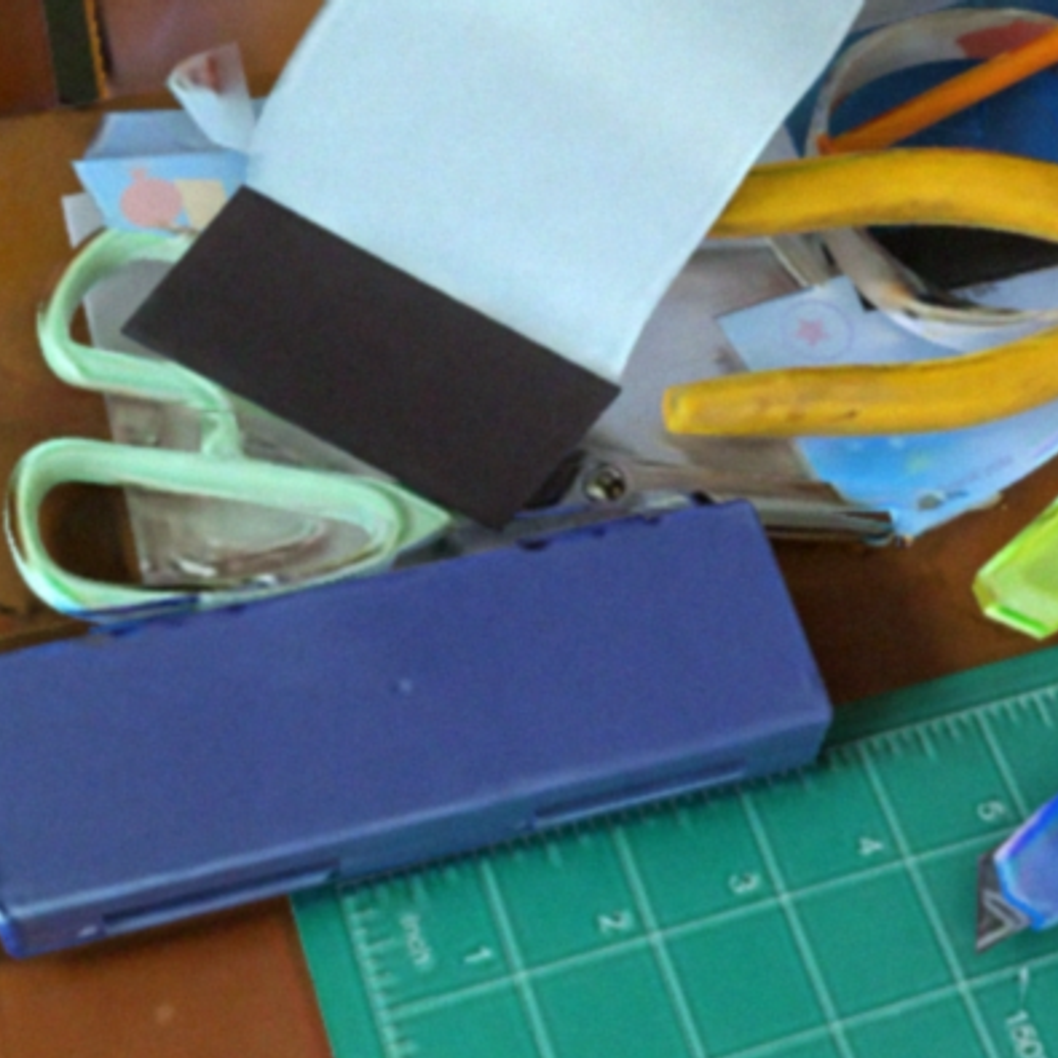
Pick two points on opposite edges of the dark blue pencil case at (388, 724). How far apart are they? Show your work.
True size ≈ 5.3 cm
Edge pixels: (353, 579), (422, 859)
Apparent size = sqrt((422 - 353)^2 + (859 - 579)^2) = 288 px
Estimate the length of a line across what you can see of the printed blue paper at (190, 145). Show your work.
True size ≈ 4.1 cm
Edge pixels: (97, 211), (256, 99)
Apparent size = sqrt((256 - 97)^2 + (211 - 99)^2) = 194 px
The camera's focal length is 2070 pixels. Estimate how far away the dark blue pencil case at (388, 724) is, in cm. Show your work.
Distance = focal length * true size / apparent size = 2070 * 5.3 / 288 = 38.1 cm
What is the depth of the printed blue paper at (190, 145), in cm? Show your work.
Distance = focal length * true size / apparent size = 2070 * 4.1 / 194 = 43.7 cm
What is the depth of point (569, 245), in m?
0.41
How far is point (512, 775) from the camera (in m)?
0.36
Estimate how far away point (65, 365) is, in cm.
40.2
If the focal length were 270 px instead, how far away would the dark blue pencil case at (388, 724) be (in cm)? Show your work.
Distance = focal length * true size / apparent size = 270 * 5.3 / 288 = 5.0 cm
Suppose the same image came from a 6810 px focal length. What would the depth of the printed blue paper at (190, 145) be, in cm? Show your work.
Distance = focal length * true size / apparent size = 6810 * 4.1 / 194 = 143.9 cm
